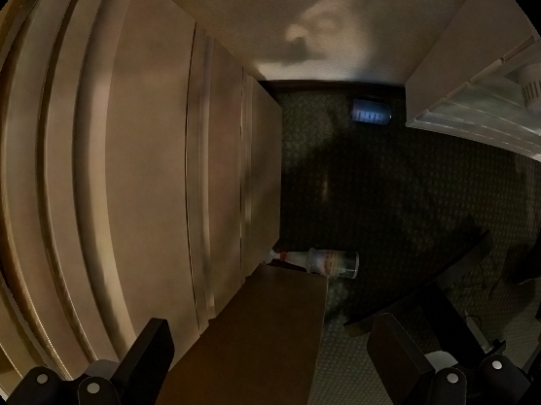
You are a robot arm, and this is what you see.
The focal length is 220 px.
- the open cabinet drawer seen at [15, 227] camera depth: 6 cm.
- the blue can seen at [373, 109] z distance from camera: 55 cm.
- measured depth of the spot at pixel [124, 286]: 14 cm.
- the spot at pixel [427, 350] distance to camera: 65 cm.
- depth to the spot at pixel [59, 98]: 8 cm.
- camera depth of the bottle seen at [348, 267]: 63 cm.
